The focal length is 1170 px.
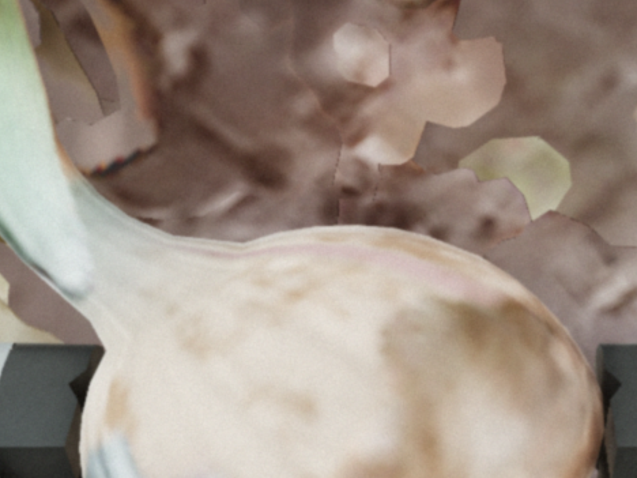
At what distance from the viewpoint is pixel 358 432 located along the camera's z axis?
10.7cm

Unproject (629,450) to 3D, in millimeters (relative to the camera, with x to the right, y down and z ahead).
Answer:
(33, 23, 122)

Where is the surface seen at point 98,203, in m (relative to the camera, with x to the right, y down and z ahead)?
(-0.024, -0.004, 0.129)

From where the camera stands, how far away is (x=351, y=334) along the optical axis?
11.2 cm

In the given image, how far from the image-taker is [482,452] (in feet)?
0.358

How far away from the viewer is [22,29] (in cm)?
12.7

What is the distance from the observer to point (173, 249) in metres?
0.128

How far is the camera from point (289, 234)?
0.129 m

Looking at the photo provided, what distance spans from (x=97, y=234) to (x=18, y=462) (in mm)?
26

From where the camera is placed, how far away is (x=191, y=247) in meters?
0.128

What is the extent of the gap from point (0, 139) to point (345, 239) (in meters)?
0.037

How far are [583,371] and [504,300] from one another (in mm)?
14

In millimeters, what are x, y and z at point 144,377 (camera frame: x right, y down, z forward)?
(-17, 14, 117)

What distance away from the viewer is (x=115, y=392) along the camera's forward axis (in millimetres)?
119

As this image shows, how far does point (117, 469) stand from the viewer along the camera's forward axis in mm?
116
